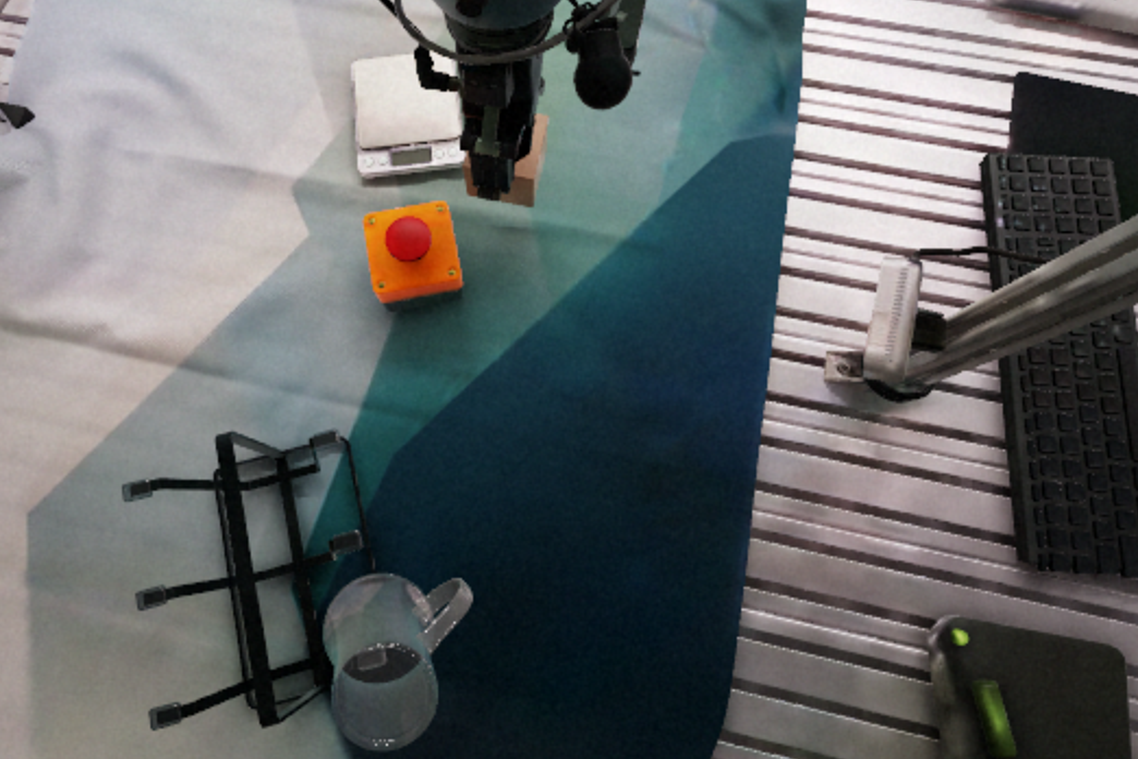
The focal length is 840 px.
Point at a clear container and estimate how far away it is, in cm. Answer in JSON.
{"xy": [378, 668], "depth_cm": 55.9}
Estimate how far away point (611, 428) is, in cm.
74.5
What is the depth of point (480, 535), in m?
0.724
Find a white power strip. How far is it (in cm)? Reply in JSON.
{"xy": [1132, 9], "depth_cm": 80.7}
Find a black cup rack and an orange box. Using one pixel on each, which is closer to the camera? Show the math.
Black cup rack: at (347, 544), depth ≈ 58.8 cm
Orange box: at (397, 260), depth ≈ 73.4 cm
Comparison: 58.8 < 73.4
Closer to the camera: black cup rack
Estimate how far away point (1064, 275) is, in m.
0.484
